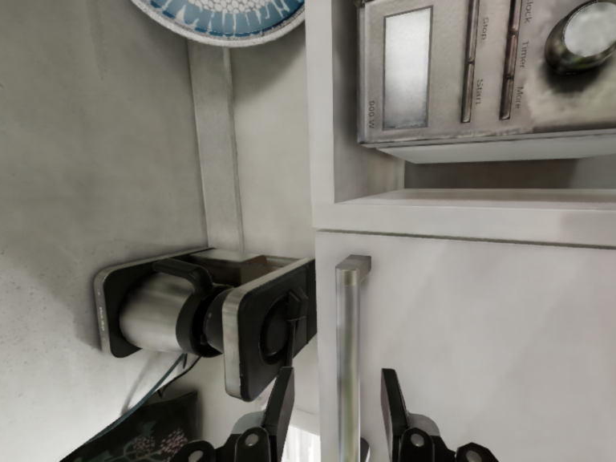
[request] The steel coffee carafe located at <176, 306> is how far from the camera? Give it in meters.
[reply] Approximately 0.502 m.
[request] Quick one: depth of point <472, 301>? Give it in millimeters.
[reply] Approximately 157 mm.
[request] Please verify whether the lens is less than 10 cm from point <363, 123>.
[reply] Nope
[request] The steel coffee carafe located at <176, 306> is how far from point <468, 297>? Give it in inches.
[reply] That's roughly 19.0 in.
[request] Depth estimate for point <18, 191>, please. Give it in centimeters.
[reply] 45.7 cm from the camera.
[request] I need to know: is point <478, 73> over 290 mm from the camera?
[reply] Nope
